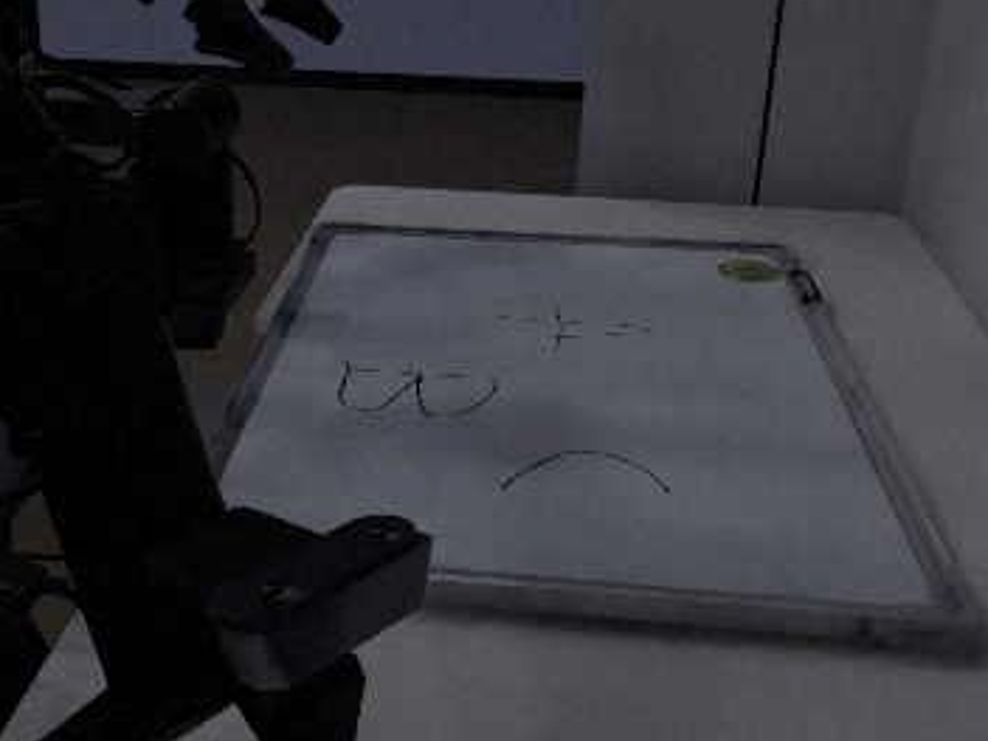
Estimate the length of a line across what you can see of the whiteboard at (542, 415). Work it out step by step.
Real size ≈ 44.5 cm
Edge pixels: (236, 387), (894, 449)
Size in pixels = √((894 − 236)² + (449 − 387)²) = 661 px
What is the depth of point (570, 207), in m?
1.379
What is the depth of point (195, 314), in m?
1.135
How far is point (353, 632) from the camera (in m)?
0.394
